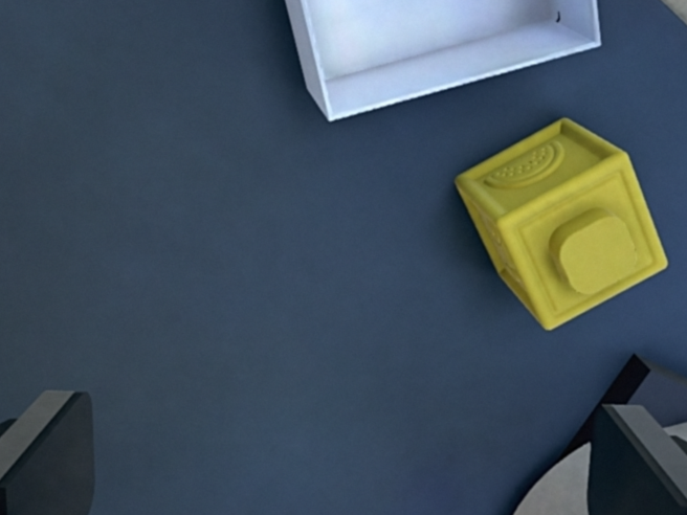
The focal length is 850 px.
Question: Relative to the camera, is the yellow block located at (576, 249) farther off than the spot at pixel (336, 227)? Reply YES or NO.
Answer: NO

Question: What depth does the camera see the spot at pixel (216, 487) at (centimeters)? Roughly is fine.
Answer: ~38cm

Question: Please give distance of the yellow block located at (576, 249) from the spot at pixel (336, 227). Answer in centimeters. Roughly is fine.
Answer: ~10cm

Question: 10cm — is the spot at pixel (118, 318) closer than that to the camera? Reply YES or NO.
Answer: NO

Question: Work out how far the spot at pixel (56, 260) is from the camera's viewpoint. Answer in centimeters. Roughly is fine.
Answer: ~33cm

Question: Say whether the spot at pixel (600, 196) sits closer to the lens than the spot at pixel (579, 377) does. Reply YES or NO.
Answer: YES

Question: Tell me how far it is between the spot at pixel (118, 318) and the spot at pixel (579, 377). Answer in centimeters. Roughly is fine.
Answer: ~21cm

